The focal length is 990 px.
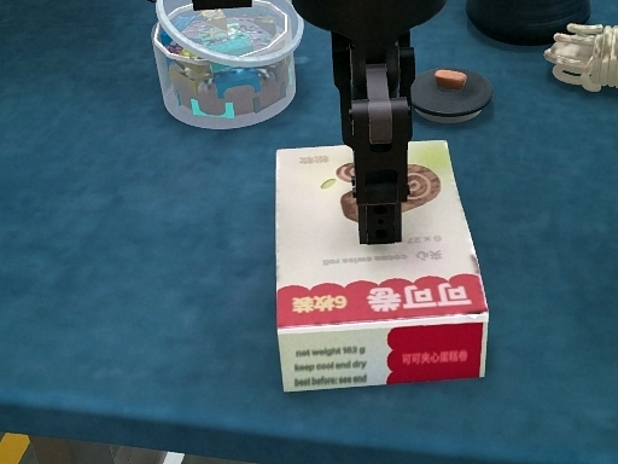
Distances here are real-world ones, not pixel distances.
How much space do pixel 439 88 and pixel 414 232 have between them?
198 millimetres

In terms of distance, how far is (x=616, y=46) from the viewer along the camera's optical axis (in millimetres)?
676

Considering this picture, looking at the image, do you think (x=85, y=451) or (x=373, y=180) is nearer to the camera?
(x=373, y=180)

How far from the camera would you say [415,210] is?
535mm

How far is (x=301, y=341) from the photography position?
1.562 feet

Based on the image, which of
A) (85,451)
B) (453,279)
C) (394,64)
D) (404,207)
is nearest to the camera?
(394,64)

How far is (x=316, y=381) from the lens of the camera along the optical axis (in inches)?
19.46

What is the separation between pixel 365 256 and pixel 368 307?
3.8 cm

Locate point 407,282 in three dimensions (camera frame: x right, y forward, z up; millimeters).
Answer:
(49, 491, -25)

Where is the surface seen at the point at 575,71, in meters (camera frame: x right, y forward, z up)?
(0.190, 0.705, 0.114)

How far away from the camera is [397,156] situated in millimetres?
446

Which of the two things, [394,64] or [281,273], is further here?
[281,273]

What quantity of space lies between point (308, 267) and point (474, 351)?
9.3 centimetres

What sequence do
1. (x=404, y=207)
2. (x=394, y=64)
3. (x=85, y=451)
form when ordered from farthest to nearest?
(x=85, y=451), (x=404, y=207), (x=394, y=64)

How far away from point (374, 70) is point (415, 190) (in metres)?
0.115

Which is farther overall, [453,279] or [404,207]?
[404,207]

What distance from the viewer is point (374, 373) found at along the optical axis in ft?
1.617

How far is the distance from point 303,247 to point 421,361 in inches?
3.38

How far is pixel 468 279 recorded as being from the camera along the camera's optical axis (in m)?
0.489

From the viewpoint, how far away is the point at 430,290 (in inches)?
19.09

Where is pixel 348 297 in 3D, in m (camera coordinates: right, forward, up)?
(0.019, 0.484, -0.032)

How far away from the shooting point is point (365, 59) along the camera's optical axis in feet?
1.463

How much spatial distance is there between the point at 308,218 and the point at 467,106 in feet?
0.621
